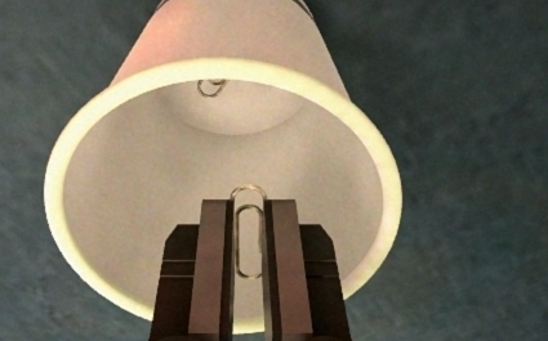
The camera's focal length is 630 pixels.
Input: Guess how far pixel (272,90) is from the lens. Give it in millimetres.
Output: Roughly 207 mm.
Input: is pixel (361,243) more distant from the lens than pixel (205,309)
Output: Yes
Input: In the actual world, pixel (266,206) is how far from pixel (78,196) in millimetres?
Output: It's about 48 mm.
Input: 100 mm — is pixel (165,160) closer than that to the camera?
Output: No
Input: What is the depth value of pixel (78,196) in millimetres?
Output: Pixel (78,196) sits about 146 mm away.
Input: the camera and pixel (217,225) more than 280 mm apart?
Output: No
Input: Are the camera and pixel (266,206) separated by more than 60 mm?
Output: Yes
